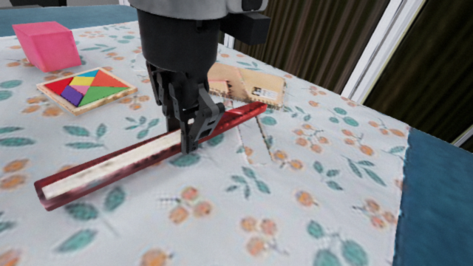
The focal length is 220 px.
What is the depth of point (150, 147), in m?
0.273
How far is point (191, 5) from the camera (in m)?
0.163
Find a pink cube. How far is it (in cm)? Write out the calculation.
Location: (46, 55)
Opposite edges: (23, 50), (74, 39)
Apparent size = sqrt((74 - 23)**2 + (50 - 39)**2) = 52 px
True size ~ 10.0 cm
Depth = focal length * true size / apparent size = 220 * 10.0 / 52 = 42.3 cm
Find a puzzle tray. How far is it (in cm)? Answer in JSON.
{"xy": [92, 104], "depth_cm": 36.8}
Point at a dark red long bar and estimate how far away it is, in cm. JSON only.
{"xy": [62, 188], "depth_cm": 21.4}
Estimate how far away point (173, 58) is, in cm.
19.2
